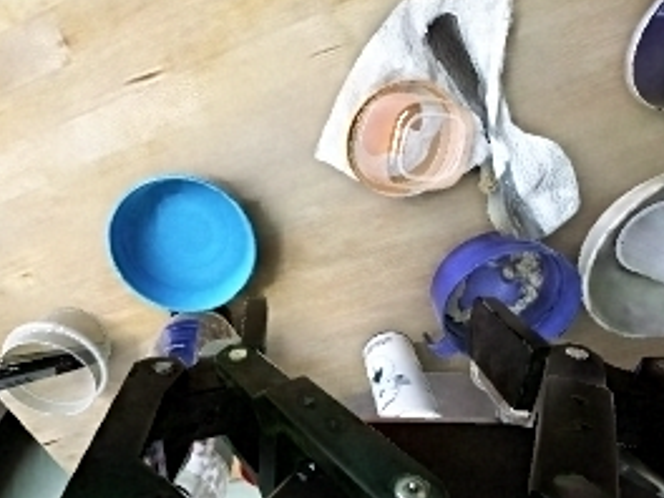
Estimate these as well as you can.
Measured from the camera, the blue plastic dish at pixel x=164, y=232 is three hundred seventy-two millimetres away.
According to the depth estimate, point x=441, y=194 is three hundred ninety-seven millimetres from the camera.
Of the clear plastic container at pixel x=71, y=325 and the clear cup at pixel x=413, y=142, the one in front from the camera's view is the clear cup.
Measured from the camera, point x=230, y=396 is one hundred five millimetres away.
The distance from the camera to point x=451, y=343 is three hundred ninety-nine millimetres.
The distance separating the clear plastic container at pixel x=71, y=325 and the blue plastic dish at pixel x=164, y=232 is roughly one hundred twenty millimetres.
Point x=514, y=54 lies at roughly three hundred sixty-two millimetres from the camera.
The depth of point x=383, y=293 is four hundred twenty-nine millimetres.
